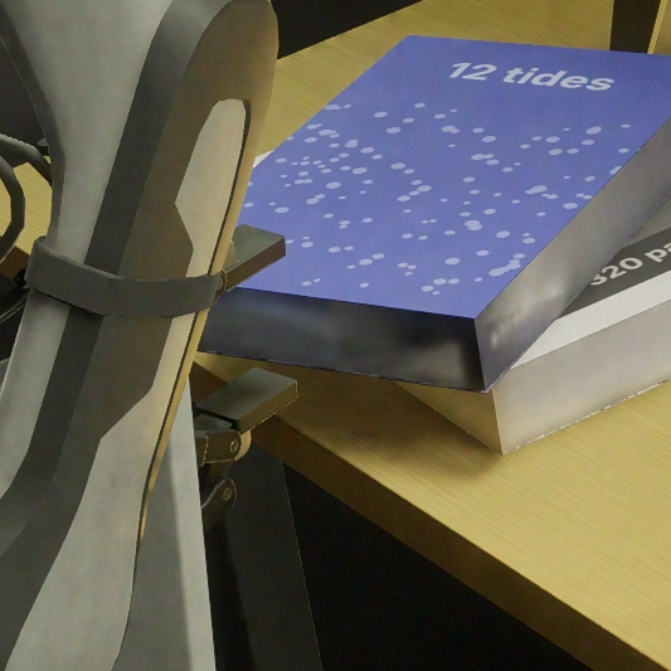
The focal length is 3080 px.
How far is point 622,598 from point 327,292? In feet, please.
0.6 ft
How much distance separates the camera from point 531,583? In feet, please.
3.8 ft
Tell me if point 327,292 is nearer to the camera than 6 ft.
yes
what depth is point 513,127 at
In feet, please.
4.4 ft
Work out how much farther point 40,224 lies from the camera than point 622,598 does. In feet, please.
1.2 ft
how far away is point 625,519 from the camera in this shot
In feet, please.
3.9 ft
